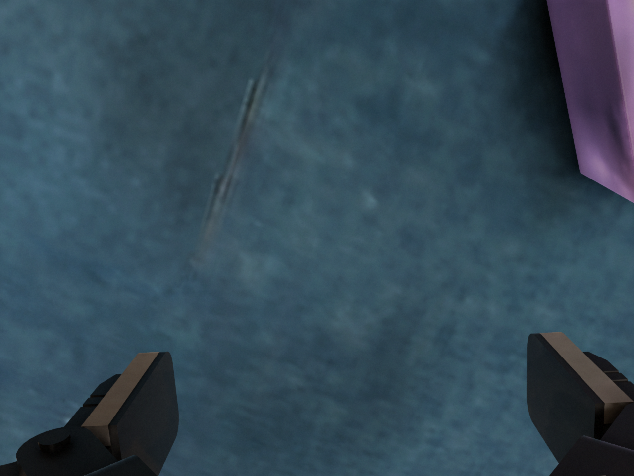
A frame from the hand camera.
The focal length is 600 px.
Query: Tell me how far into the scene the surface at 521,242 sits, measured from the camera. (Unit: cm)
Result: Looks like 22.0 centimetres.
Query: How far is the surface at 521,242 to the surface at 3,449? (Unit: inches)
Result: Around 8.9 inches.
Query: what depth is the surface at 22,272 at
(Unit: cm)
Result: Somewhere near 22.6 centimetres.
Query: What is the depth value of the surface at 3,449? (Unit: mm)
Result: I'd say 252 millimetres.
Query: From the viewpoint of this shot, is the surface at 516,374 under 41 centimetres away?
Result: yes
